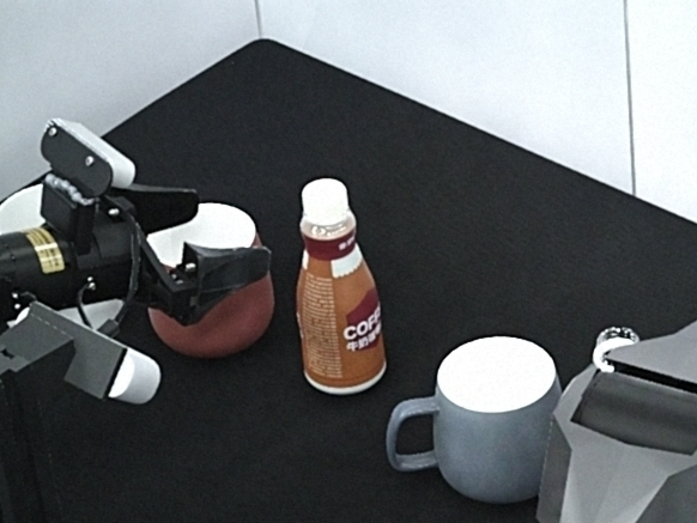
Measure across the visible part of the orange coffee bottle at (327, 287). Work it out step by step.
True size ≈ 5.5 cm
Endpoints: (297, 291), (374, 283)
Apparent size = √((374 − 297)² + (291 − 283)²) = 77 px
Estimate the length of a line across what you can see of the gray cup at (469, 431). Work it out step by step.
True size ≈ 10.7 cm
Endpoints: (456, 490), (492, 338)
Apparent size = √((492 − 456)² + (490 − 338)²) = 156 px
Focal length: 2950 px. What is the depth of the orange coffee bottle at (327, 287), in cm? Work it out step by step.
Distance = focal length × true size / apparent size = 2950 × 5.5 / 77 = 210.7 cm
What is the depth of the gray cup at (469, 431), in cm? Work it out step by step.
Distance = focal length × true size / apparent size = 2950 × 10.7 / 156 = 202.3 cm
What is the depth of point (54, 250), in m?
1.906
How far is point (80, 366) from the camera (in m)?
1.542
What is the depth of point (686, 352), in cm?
155.9
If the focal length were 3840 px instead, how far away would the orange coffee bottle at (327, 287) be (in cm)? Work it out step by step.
Distance = focal length × true size / apparent size = 3840 × 5.5 / 77 = 274.3 cm
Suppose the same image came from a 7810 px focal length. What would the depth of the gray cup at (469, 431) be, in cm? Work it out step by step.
Distance = focal length × true size / apparent size = 7810 × 10.7 / 156 = 535.7 cm
